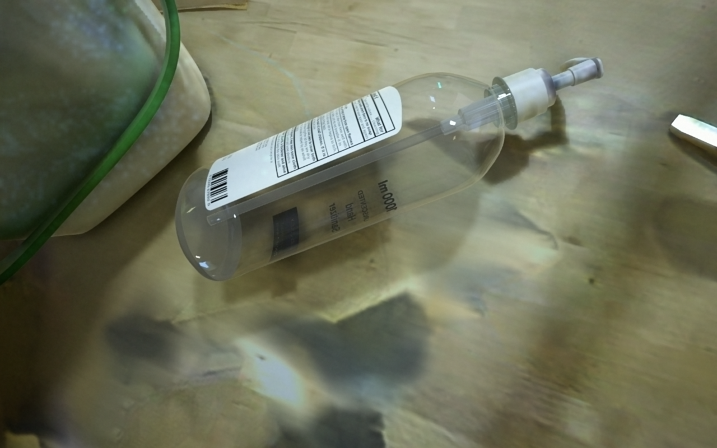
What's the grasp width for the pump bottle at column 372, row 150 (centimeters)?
7.7
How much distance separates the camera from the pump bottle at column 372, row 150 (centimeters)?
22.6
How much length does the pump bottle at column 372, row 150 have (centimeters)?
21.2
